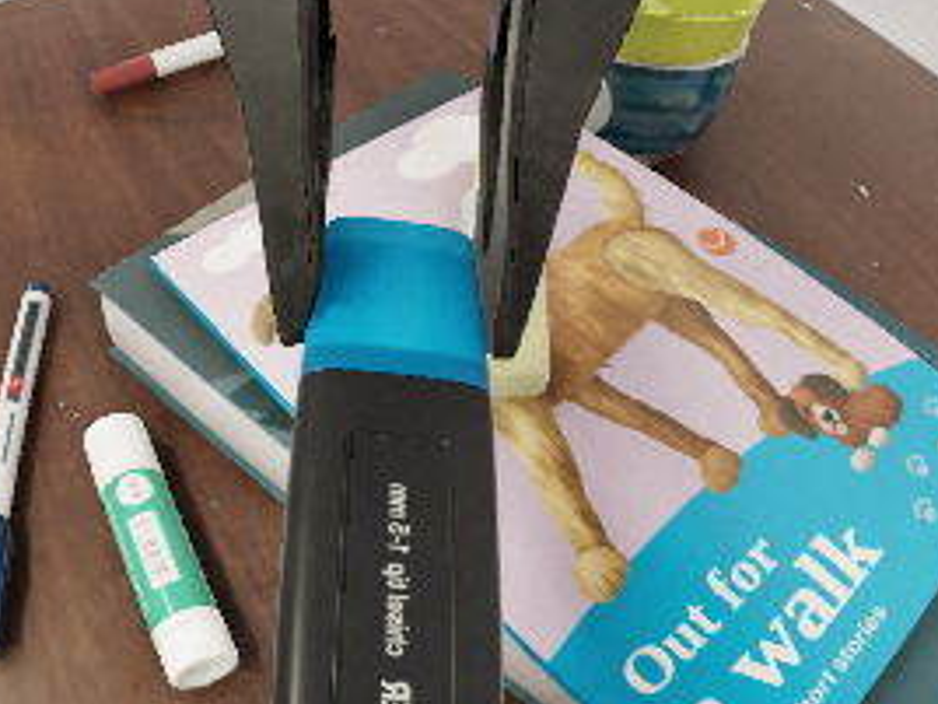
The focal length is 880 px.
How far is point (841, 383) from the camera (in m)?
0.231
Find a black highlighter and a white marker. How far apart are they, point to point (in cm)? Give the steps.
Black highlighter: pixel (358, 628), depth ≈ 9.3 cm
White marker: pixel (12, 432), depth ≈ 25.5 cm
Difference across the image ≈ 11.7 cm
Depth difference = 25.5 - 9.3 = 16.2 cm
Total distance = √(difference across the image² + depth difference²) = √(11.7² + 16.2²) = 20.0 cm
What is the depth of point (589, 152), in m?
0.296
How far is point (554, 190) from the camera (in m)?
0.113
